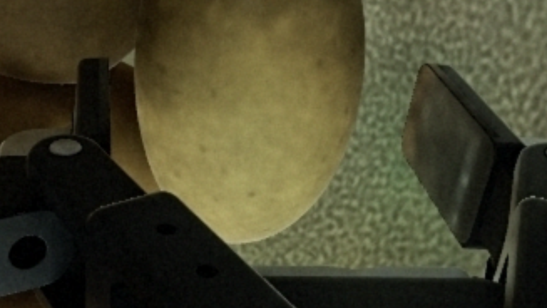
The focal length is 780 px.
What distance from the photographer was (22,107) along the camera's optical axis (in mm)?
181

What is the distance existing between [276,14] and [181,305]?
0.281 feet

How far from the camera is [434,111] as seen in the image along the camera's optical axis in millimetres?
163

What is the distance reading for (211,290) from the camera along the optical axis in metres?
0.085

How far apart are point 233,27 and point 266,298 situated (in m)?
0.082

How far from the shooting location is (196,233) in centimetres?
9.3

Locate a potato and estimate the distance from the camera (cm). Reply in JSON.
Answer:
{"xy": [235, 149], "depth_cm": 16.6}

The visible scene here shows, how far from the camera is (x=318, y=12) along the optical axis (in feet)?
0.520

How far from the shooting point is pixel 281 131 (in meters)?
0.165

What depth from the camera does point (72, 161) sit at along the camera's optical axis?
11.2cm

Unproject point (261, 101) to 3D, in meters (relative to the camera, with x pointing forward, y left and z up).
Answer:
(0.161, 0.003, 0.011)

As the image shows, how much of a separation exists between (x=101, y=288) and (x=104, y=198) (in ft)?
0.042

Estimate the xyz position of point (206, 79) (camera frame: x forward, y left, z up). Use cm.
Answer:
(16.0, 1.4, 1.5)

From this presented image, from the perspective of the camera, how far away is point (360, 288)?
10.0cm
